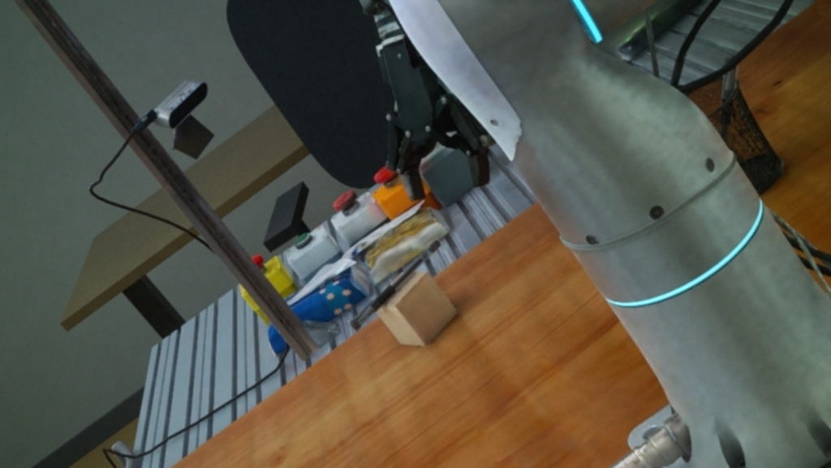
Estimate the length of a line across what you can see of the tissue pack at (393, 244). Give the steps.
True span ~ 13.5 cm
Edge pixels: (366, 264), (438, 211)
Span in the image = sqrt((438 - 366)**2 + (264 - 211)**2) = 89 px
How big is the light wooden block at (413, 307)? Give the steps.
True span ~ 7.0 cm
Edge pixels: (396, 290), (438, 332)
Span in the image = sqrt((438 - 396)**2 + (332 - 290)**2) = 59 px
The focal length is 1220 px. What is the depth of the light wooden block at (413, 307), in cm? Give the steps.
Distance = focal length * true span / span in the image = 1220 * 7.0 / 59 = 144.7 cm
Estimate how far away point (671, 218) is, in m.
0.75
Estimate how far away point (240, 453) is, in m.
1.48
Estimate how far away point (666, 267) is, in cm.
76.5
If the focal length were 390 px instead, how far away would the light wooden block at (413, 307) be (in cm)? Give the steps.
Distance = focal length * true span / span in the image = 390 * 7.0 / 59 = 46.3 cm
